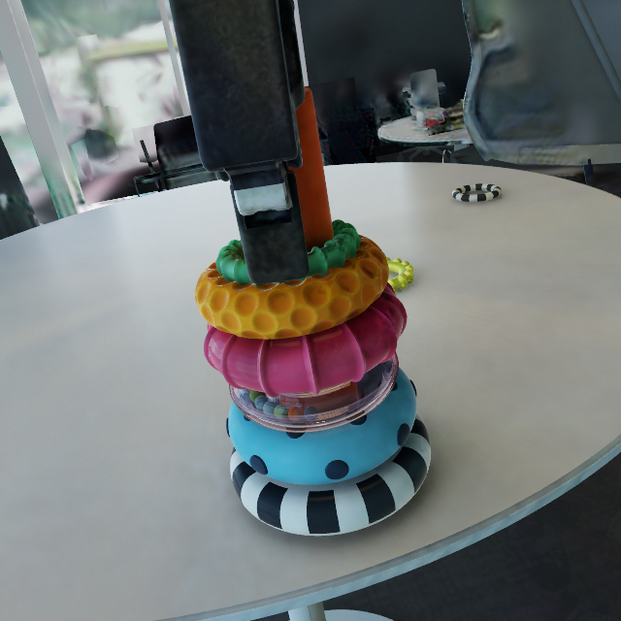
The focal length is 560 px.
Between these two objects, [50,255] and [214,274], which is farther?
[50,255]

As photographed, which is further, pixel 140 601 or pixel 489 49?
pixel 489 49

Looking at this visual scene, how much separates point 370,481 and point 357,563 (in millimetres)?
35

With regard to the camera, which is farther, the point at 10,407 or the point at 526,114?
the point at 526,114

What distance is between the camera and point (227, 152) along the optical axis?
0.155 m

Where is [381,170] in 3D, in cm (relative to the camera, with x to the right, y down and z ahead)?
(11.9, -23.5, 93.9)

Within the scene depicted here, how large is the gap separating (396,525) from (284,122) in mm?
196

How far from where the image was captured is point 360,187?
2.800ft

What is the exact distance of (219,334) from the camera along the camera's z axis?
0.249m

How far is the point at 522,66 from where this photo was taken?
53.21 inches

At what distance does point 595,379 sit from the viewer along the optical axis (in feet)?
1.130

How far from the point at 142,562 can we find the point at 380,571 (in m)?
0.113

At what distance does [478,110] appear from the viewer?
1379 mm

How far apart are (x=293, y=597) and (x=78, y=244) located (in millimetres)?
676

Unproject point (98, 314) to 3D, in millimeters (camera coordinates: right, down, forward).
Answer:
(-208, 4, 549)

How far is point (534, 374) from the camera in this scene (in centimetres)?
35.9

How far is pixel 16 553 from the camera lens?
0.930ft
